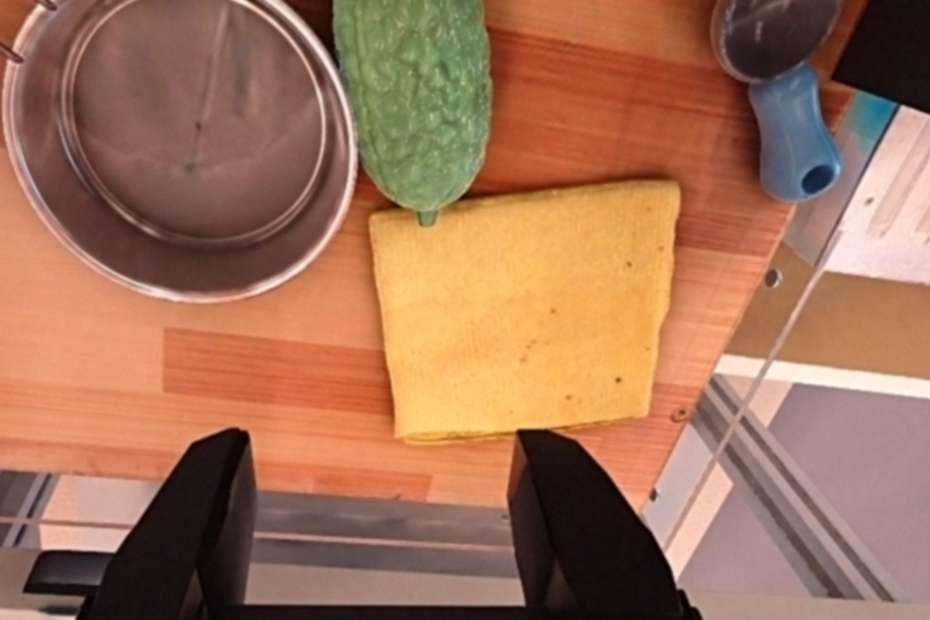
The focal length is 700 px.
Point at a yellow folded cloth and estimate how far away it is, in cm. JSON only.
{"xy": [469, 336], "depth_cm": 26.4}
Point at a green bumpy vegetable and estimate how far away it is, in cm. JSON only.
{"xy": [400, 24], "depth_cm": 17.3}
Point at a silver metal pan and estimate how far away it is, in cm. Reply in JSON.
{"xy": [143, 159], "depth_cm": 22.5}
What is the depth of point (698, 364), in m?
0.283
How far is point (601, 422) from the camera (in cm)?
29.1
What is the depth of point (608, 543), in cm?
10.9
